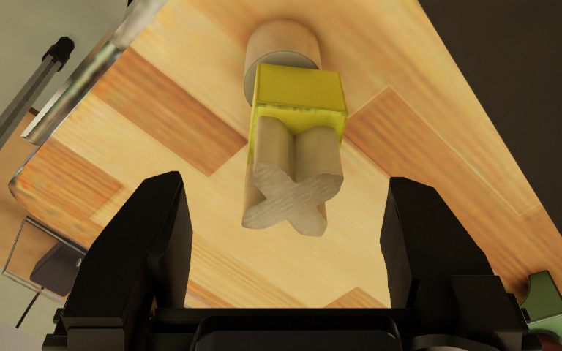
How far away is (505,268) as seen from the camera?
29.0cm

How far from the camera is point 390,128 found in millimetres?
236

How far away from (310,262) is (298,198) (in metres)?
0.14

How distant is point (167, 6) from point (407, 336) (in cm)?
15.1

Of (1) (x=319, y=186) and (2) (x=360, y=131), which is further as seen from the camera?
(2) (x=360, y=131)

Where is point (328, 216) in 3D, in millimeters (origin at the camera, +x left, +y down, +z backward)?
(-24, 20, -267)

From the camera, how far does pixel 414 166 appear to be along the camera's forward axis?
0.816ft

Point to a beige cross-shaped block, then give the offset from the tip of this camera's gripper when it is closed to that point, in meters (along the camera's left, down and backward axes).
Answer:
(272, 194), offset (0.004, -0.004, -0.003)

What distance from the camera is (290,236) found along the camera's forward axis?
0.904ft

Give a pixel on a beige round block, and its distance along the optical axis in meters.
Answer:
(276, 33), 0.194 meters

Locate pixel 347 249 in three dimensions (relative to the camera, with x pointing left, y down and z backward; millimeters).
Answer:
(-34, 39, -282)

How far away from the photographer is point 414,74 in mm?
220

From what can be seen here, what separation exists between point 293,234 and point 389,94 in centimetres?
8.9

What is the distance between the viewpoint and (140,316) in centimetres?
10.9

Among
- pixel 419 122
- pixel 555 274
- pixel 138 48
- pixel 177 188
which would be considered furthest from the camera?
pixel 555 274

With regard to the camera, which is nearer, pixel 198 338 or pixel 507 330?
pixel 198 338

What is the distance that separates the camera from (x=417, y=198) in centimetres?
13.3

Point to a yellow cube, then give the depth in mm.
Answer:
(282, 93), 168 mm

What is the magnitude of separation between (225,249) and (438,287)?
0.18m

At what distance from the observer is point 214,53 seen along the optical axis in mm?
214
